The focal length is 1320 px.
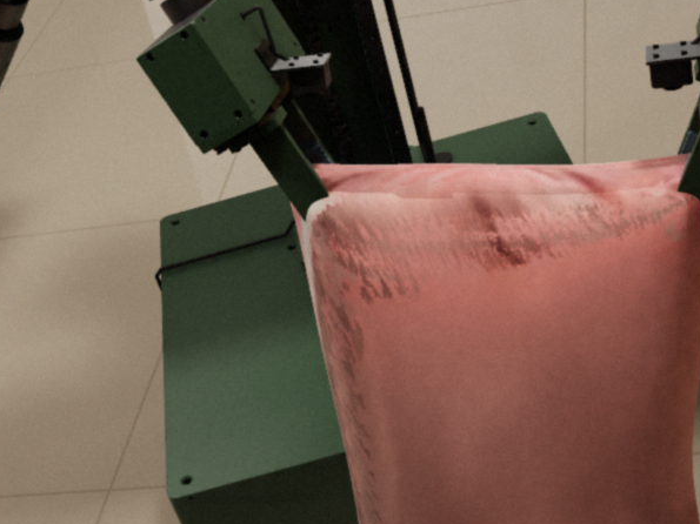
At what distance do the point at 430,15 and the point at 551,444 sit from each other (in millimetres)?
1748

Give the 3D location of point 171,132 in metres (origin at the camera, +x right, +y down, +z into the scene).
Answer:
(-0.325, -0.236, 2.389)

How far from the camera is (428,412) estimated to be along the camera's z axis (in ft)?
2.862

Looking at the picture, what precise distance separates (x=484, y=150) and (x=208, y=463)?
1.847ft

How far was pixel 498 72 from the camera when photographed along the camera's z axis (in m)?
2.279

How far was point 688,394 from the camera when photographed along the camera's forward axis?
2.849 feet

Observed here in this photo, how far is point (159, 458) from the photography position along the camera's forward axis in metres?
1.696

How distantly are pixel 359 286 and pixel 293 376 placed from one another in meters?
0.540

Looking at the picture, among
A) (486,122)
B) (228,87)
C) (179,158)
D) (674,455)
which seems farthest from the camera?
(179,158)

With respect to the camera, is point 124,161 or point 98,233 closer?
point 98,233

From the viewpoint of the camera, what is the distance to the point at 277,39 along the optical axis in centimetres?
87.9

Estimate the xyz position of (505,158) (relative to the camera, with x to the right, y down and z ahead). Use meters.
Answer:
(0.190, -0.127, 1.612)

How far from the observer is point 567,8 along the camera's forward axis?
2.403 meters

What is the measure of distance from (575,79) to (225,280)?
89.6 centimetres

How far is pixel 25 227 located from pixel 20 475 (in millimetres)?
622

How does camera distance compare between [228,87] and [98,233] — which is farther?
[98,233]

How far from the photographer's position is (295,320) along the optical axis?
1.455 metres

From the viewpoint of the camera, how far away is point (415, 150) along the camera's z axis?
5.398ft

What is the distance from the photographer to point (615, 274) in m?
0.805

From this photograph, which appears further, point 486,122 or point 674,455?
point 486,122

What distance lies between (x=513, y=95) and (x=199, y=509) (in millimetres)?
1133

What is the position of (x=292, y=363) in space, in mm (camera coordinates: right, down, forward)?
(-61, 108, 1396)

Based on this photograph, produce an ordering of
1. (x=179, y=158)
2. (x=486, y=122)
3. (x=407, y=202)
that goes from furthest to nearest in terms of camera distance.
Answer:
(x=179, y=158)
(x=486, y=122)
(x=407, y=202)
